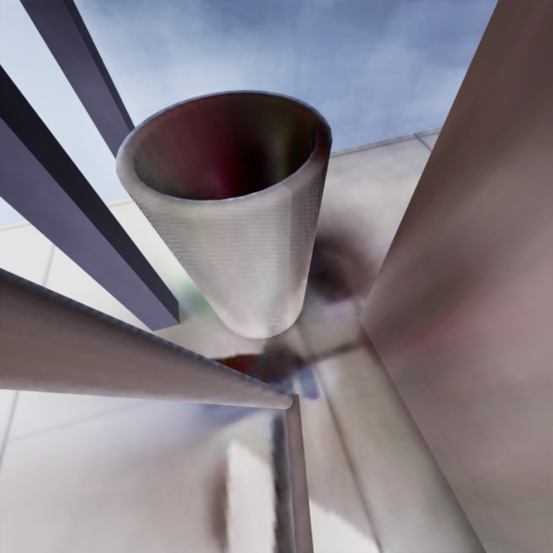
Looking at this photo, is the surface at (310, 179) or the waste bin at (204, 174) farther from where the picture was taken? Between the surface at (310, 179) and the waste bin at (204, 174), the more distant from the lens is the waste bin at (204, 174).
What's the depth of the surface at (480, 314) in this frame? Relative to the camera, the surface at (480, 314) sits at a depth of 18.0 cm.
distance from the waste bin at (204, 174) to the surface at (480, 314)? The Euclidean distance from the waste bin at (204, 174) to the surface at (480, 314) measures 28.1 cm.
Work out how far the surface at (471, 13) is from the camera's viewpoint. Measured from the camera, the surface at (471, 13) is 46.6 cm away.
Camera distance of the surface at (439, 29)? From the look of it, the surface at (439, 29) is 47.2 cm from the camera.
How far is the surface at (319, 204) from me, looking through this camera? From the look of it, the surface at (319, 204) is 23.2 cm from the camera.
